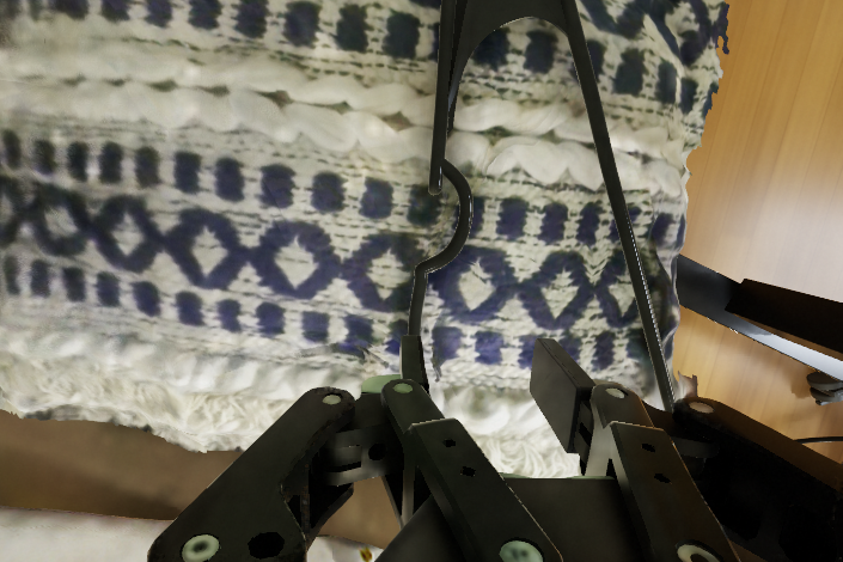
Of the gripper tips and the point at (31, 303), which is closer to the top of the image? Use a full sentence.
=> The point at (31, 303) is nearer the top of the image than the gripper tips.
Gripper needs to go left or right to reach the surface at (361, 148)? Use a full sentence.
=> From the hand's current position, the surface at (361, 148) is to the left.
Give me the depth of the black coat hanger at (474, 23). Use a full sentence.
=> Measured from the camera, the black coat hanger is 0.18 m away.
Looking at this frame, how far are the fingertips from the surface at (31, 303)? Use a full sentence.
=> The separation between the fingertips and the surface at (31, 303) measures 0.24 m.
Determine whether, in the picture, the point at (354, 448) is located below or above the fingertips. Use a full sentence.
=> The point at (354, 448) appears below the fingertips in the picture.
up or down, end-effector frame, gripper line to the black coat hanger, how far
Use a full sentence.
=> The up/down move of the end effector in its own frame that lines it up with the black coat hanger is 0.12 m up.
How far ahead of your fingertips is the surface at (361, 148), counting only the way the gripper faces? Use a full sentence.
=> The forward offset of the surface at (361, 148) from the gripper's fingertips along the tool axis is 0.06 m.
